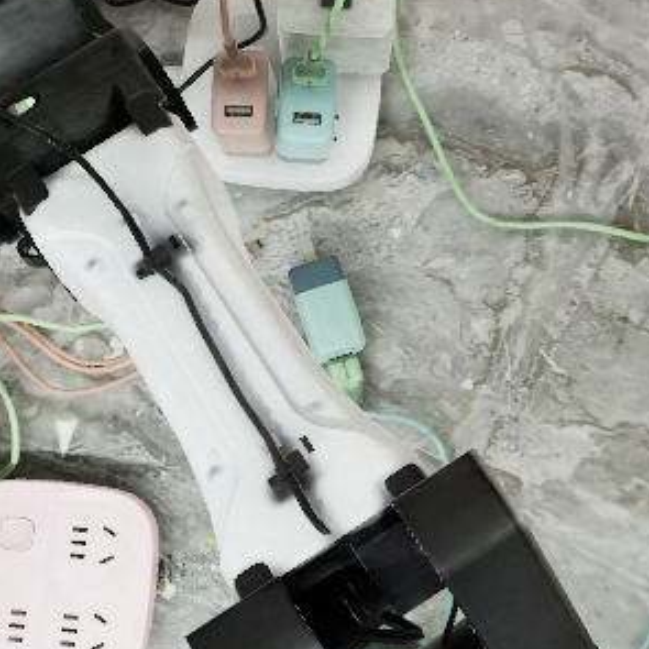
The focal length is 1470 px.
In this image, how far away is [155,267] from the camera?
451 mm

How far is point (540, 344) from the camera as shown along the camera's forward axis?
75.0 centimetres

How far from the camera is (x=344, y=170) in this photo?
2.393 feet

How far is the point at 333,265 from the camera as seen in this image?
71.3 cm

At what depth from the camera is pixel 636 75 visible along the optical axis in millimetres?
765

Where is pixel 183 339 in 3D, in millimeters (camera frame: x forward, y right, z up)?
(437, -42, -5)

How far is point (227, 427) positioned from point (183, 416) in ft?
0.055

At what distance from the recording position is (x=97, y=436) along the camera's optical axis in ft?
2.444

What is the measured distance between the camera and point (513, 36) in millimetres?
767

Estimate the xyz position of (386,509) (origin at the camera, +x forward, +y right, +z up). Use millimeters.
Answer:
(386, 16, -49)

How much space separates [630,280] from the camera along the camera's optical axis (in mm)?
753
